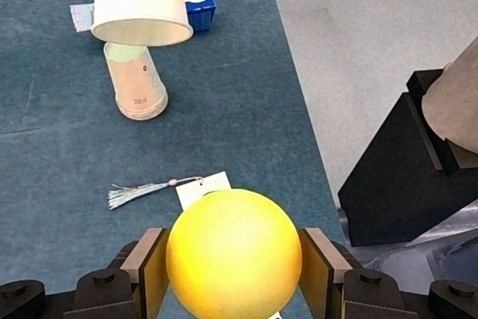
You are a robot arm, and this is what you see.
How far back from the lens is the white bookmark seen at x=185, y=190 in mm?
The camera is 434 mm from the white bookmark seen at x=185, y=190.

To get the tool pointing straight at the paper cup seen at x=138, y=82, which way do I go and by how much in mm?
The offset is 119 mm left and 95 mm up.

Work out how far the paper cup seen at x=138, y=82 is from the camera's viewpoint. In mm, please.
It's roughly 434 mm from the lens.

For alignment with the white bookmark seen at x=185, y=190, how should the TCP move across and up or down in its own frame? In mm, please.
The in-plane displacement from the gripper axis to the white bookmark seen at x=185, y=190 amounts to 58 mm left and 44 mm down.

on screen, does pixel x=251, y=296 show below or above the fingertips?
In the shot, pixel x=251, y=296 is below the fingertips.

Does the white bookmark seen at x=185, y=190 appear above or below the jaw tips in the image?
The white bookmark seen at x=185, y=190 appears above the jaw tips in the image.

